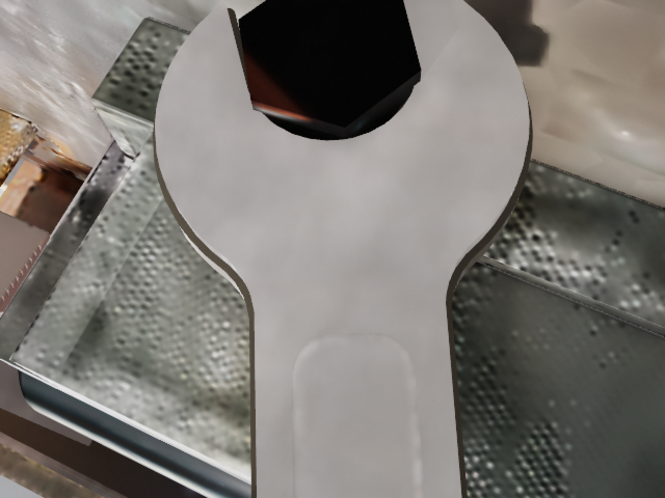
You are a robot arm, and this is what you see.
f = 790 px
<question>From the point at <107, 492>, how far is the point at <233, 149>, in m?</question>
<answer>0.337 m.</answer>
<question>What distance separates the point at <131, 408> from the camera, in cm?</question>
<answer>22.5 cm.</answer>
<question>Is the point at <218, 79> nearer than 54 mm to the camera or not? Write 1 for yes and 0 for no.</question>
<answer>0</answer>
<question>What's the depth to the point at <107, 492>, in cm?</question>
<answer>39.8 cm.</answer>
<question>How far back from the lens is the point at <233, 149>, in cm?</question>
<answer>10.6 cm.</answer>
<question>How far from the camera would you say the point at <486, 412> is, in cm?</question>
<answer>21.9 cm.</answer>
